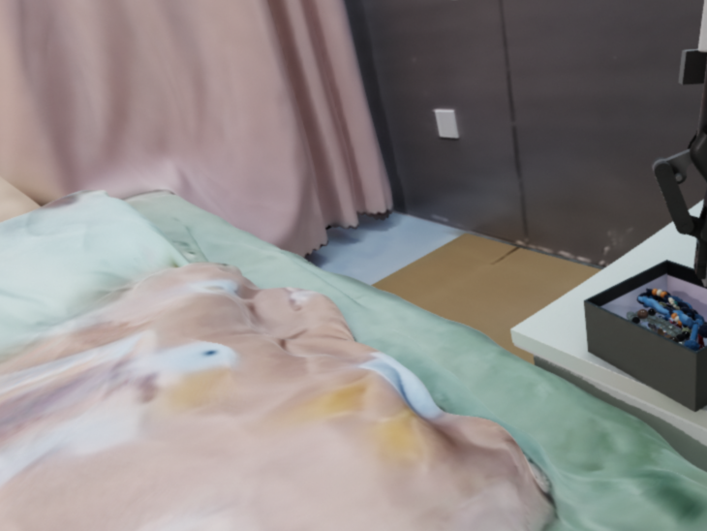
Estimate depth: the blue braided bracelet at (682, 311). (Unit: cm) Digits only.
47
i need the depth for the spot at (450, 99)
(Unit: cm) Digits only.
174
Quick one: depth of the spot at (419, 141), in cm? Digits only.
196
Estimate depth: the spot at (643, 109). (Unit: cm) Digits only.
122
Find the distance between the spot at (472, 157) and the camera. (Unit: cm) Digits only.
176
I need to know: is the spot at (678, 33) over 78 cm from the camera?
yes
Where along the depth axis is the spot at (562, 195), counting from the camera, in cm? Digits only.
152
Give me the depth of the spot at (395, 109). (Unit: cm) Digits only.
200
